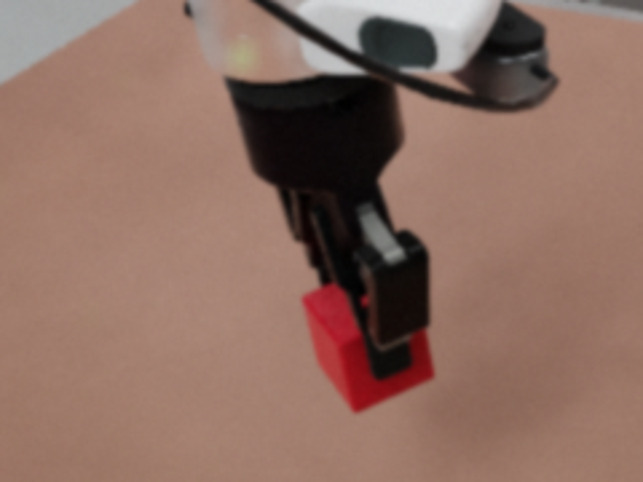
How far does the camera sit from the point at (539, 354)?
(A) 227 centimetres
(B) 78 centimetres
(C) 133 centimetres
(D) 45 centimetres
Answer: (B)
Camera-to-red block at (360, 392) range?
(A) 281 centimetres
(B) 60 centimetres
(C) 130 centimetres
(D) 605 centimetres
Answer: (B)
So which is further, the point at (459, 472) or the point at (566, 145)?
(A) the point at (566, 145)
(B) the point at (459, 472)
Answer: (A)
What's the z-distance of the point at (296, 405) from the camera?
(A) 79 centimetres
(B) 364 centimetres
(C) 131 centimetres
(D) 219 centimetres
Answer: (A)
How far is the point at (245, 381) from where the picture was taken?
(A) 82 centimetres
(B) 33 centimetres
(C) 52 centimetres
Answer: (A)
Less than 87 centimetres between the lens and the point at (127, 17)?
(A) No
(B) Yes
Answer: (A)
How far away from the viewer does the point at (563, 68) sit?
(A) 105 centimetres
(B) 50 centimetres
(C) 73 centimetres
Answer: (A)
